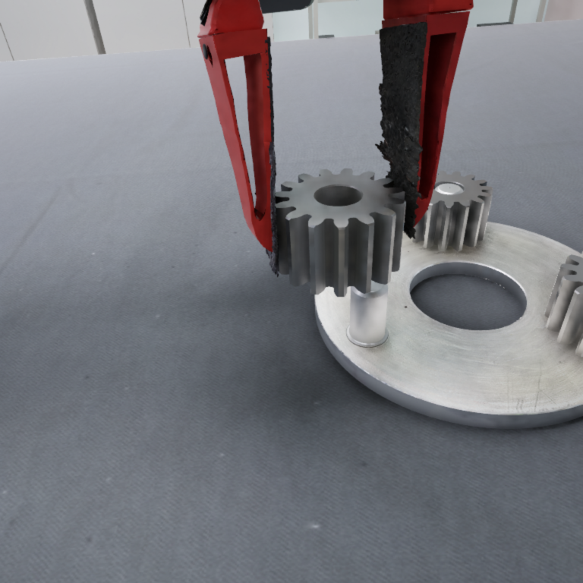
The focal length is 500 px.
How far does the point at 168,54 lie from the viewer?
70.1 centimetres

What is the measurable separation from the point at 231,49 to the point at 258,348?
124 millimetres

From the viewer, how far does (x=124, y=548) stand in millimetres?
149

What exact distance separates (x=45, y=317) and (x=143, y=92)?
1.272 ft

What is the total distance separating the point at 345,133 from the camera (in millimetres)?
415

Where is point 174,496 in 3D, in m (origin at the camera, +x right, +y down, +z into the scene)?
(-0.038, 0.067, 0.162)

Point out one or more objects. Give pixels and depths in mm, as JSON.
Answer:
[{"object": "metal gear", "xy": [320, 235], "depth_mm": 146}]

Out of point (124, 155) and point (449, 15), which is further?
point (124, 155)

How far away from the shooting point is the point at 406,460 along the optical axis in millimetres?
168

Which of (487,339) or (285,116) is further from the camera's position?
(285,116)

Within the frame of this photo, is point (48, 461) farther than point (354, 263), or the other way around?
point (48, 461)

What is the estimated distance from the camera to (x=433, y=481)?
0.161 metres

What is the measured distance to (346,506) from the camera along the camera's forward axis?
156mm

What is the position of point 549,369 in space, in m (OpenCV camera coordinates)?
(0.096, 0.029, 0.186)

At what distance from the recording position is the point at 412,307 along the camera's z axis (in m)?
0.218

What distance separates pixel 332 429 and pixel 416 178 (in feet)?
0.300

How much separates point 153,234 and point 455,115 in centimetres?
29.1

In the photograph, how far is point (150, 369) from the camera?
0.209 metres
